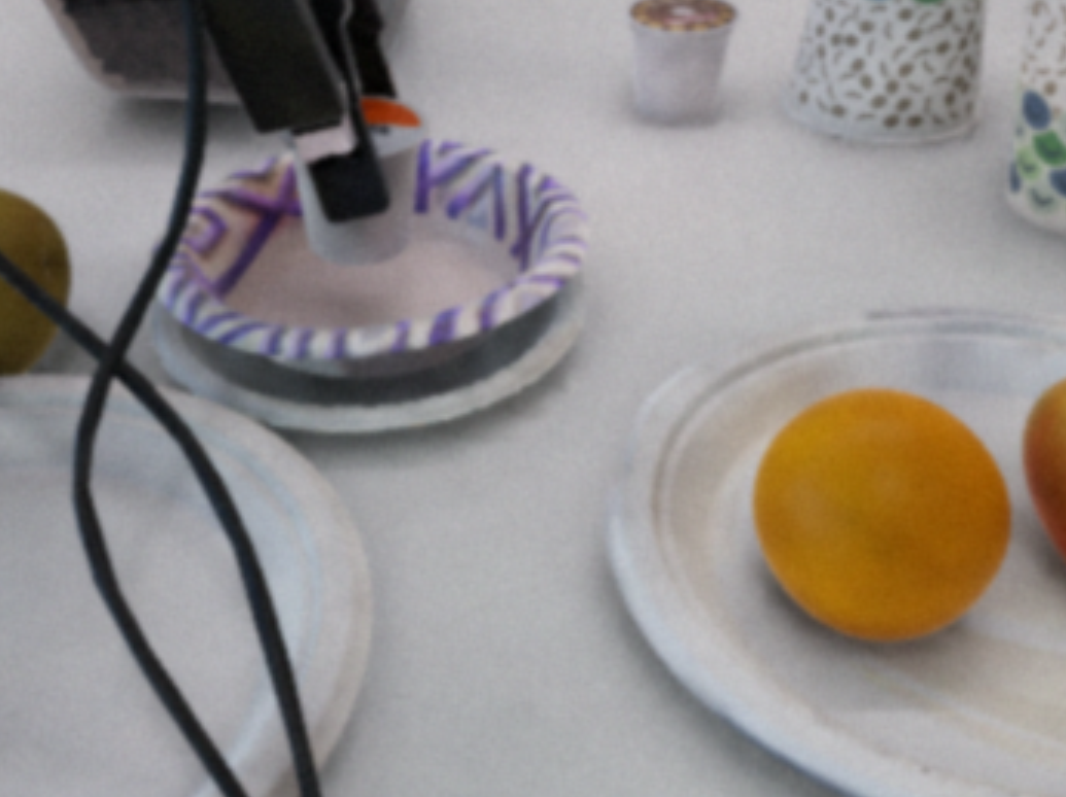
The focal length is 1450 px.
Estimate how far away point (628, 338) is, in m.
0.507
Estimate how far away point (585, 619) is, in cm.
39.8
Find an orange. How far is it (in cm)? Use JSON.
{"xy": [838, 535], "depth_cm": 36.4}
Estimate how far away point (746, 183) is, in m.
0.595
